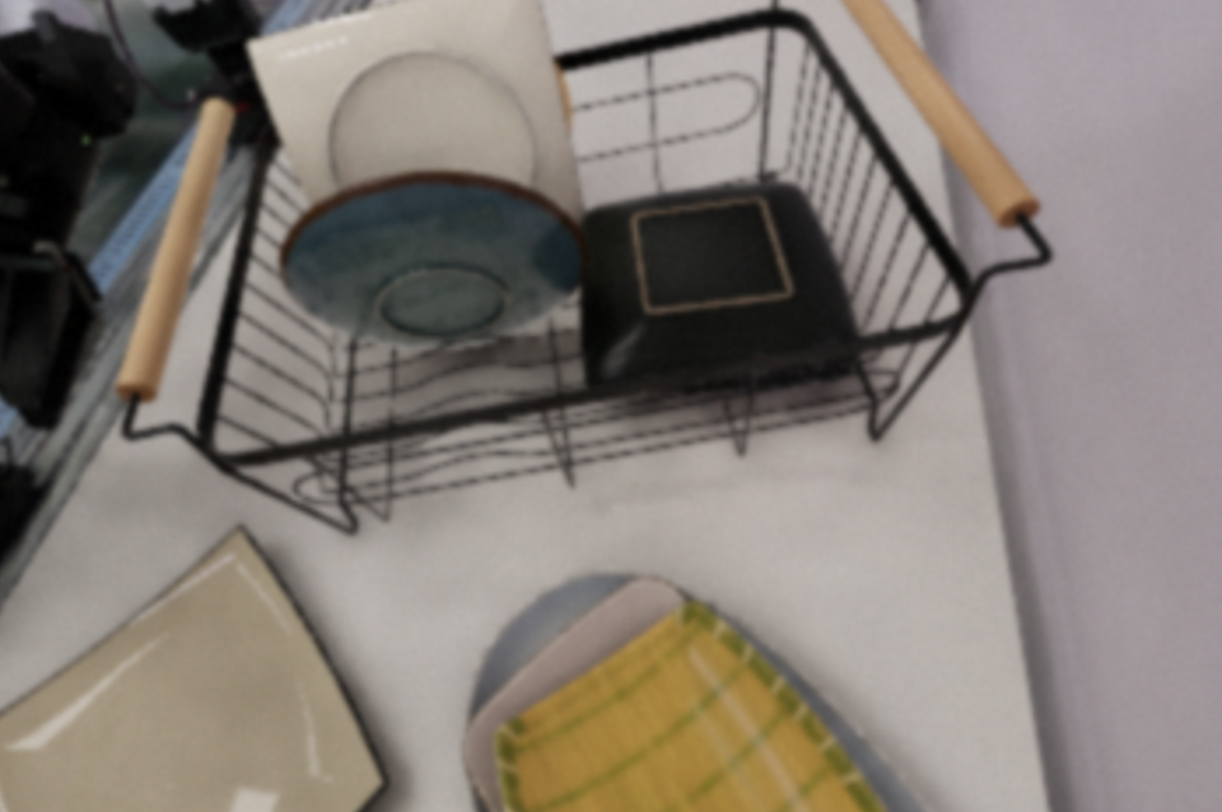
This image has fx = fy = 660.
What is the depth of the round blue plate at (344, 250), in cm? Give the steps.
Physical size ≈ 20.5 cm
Edges: (280, 260), (587, 260)
Size in pixels = 587 - 280 = 307 px
Depth = focal length * physical size / size in pixels = 660 * 20.5 / 307 = 44.1 cm
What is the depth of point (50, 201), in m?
0.417
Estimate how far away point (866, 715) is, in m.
0.381
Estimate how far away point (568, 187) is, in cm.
54.5
